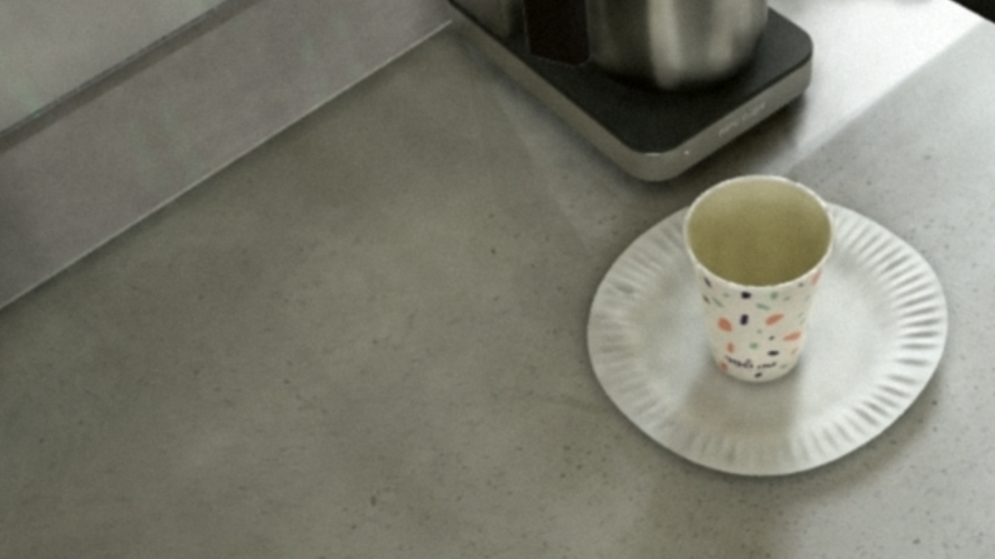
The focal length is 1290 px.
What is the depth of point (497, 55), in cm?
98.2
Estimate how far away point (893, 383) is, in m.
0.802
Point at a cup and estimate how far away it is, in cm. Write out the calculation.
Location: (763, 305)
Endpoints: (718, 364), (777, 176)
Size in the image = √((777 - 718)² + (364 - 176)²) = 197 px
Actual size ≈ 12.4 cm
Depth = focal length × actual size / size in the image = 1290 × 12.4 / 197 = 81.2 cm
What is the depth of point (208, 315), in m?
0.893
